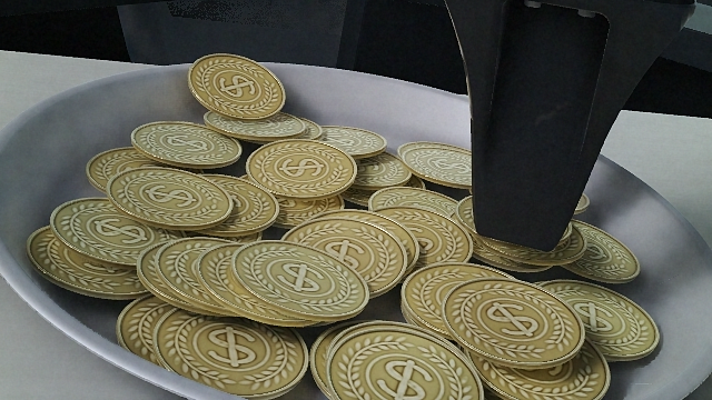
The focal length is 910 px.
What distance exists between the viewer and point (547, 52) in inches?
8.38

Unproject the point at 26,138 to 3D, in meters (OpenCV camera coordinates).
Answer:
(-0.091, -0.017, 0.250)

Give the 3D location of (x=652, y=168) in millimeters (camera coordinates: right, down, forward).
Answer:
(116, -12, 355)

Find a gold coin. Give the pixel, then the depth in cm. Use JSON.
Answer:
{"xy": [521, 335], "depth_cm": 21.0}

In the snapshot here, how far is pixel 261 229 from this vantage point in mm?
247

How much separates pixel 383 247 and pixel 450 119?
0.346 feet

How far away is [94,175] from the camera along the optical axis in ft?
0.856

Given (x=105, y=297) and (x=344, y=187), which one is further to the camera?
(x=344, y=187)

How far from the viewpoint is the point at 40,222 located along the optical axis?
0.770ft

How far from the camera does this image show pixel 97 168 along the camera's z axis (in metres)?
0.265

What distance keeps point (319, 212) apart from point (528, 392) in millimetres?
90

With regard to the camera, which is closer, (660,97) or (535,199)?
(535,199)

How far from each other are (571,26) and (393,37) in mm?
262

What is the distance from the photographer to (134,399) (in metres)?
0.187

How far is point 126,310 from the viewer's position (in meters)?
0.203

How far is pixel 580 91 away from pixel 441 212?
2.86 inches

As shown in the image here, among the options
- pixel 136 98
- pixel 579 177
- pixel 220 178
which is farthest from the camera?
pixel 136 98

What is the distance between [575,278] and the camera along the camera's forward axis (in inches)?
10.30
